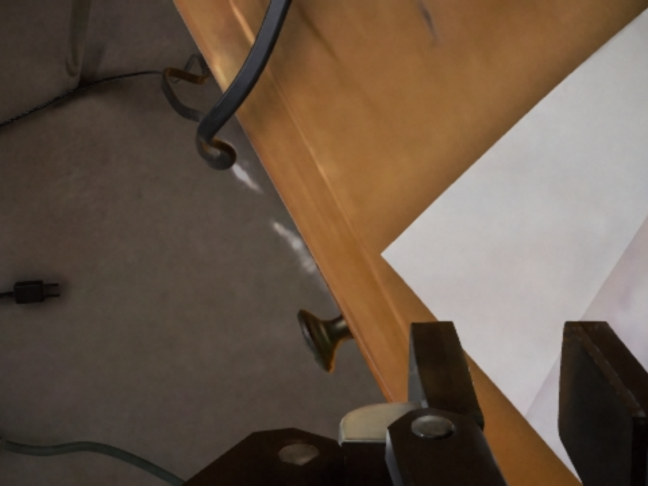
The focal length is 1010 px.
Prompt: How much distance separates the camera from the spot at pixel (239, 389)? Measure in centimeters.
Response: 113.1cm

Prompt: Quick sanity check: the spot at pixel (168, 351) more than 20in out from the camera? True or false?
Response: True

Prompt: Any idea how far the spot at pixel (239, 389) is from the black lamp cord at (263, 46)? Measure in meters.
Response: 0.872m

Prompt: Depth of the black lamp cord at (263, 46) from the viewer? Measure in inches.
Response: 11.4in

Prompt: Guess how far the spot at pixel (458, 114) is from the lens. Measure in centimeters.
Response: 31.4cm

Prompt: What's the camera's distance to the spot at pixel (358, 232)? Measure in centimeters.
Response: 32.2cm

